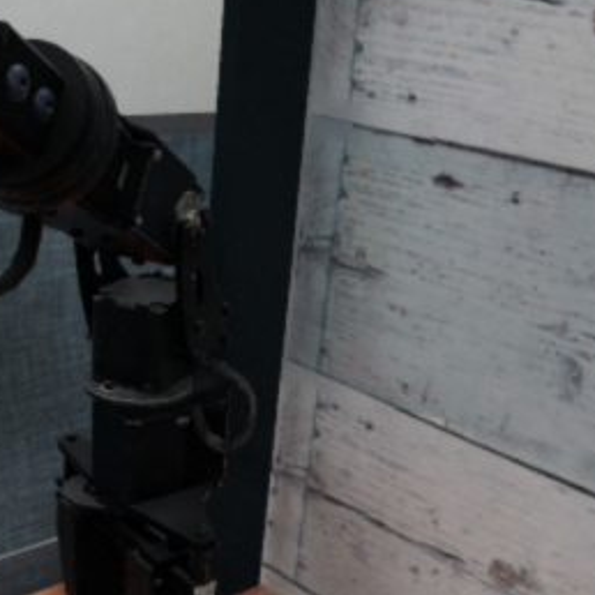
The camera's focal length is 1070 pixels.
What's the camera depth reading for point x=566, y=187? Roughly is fine.
Point x=566, y=187 lies at roughly 0.36 metres from the camera.
From the camera's point of view, is point x=231, y=515 or point x=54, y=164 farther away?
Of point x=54, y=164 and point x=231, y=515, the one sitting further away is point x=231, y=515.
How much distance separates the camera from point x=441, y=400? Roughly is fine.
Point x=441, y=400 lies at roughly 0.41 metres from the camera.
